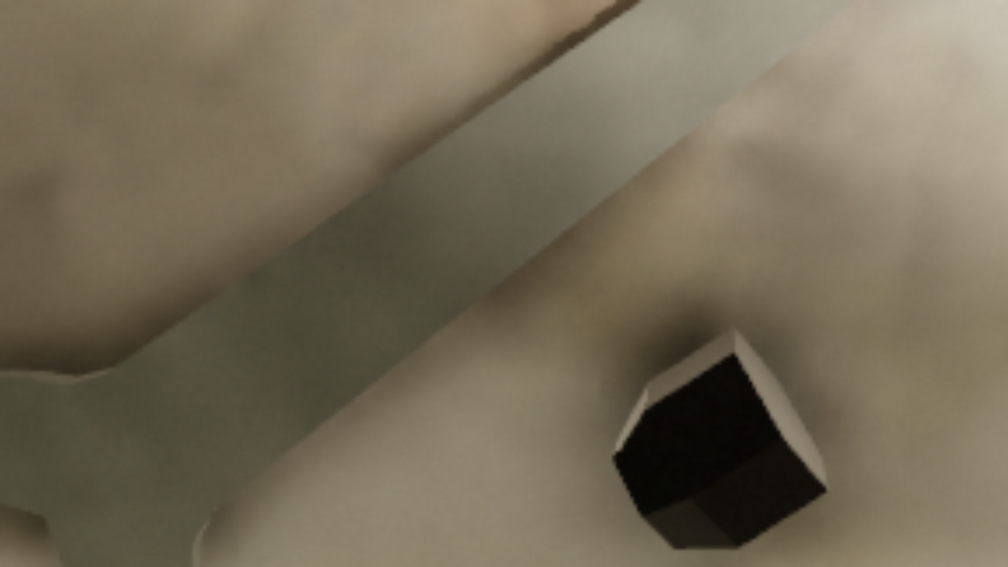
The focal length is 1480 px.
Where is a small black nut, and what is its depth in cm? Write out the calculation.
Pixel: (712, 421)
Opposite edges: (661, 373), (763, 531)
Span in pixels = √((763 - 661)² + (531 - 373)²) = 188 px
Real span ≈ 1.9 cm
Depth = focal length · real span / span in pixels = 1480 · 1.9 / 188 = 15.0 cm
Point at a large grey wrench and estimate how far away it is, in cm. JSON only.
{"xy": [281, 379], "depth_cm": 16.2}
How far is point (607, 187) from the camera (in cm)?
16.0
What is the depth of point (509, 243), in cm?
16.1
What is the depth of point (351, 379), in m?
0.16
